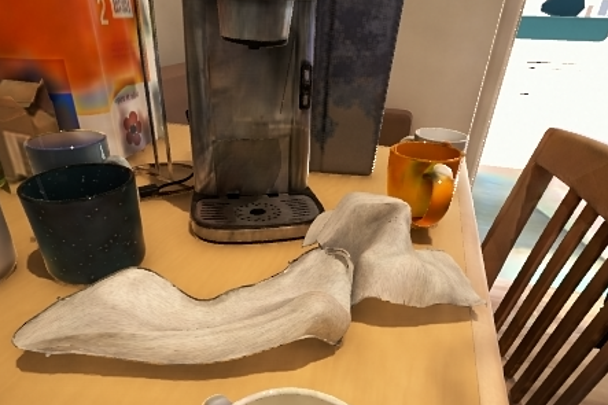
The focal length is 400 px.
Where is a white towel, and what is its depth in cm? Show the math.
Pixel: (142, 305)
Opposite edges: (28, 350), (427, 247)
Apparent size = √((427 - 28)² + (350 - 247)²) = 412 px
Physical size ≈ 35.5 cm
Distance = focal length × physical size / apparent size = 400 × 35.5 / 412 = 34.5 cm
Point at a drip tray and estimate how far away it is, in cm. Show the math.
Pixel: (229, 213)
Opposite edges: (197, 212), (316, 206)
Apparent size = √((316 - 197)² + (212 - 206)²) = 119 px
Physical size ≈ 15.2 cm
Distance = focal length × physical size / apparent size = 400 × 15.2 / 119 = 51.1 cm
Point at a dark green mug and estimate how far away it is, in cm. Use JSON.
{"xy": [100, 238], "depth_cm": 38.0}
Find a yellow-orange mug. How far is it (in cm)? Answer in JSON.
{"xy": [415, 169], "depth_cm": 47.2}
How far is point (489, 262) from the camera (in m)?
0.701
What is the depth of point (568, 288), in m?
0.490
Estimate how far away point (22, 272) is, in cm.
42.0
